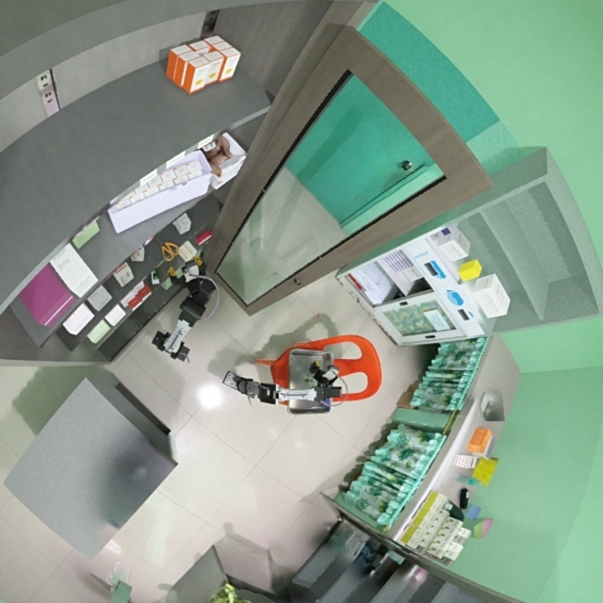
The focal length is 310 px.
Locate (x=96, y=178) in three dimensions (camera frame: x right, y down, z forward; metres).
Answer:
(-0.422, -0.253, 0.497)

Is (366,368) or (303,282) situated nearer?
(303,282)

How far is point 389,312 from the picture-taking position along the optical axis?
243.8cm

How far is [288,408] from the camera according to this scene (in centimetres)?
170.9

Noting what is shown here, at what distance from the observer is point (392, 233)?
75.5 centimetres

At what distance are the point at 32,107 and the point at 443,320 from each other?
2417mm

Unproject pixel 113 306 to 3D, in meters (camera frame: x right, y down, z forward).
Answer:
(-0.747, 0.021, 1.060)

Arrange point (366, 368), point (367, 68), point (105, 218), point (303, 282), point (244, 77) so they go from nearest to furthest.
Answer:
point (367, 68) → point (244, 77) → point (105, 218) → point (303, 282) → point (366, 368)

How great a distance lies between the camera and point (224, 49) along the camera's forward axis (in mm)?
585

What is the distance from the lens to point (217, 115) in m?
0.641

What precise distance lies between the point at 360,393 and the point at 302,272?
0.914 metres

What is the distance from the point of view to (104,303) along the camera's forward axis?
1023 mm

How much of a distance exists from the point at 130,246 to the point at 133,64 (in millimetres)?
539

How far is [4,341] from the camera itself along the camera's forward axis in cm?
45.5

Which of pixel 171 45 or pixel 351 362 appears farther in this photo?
pixel 351 362

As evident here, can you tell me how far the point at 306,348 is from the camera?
6.238 feet

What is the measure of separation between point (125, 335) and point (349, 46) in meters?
1.809
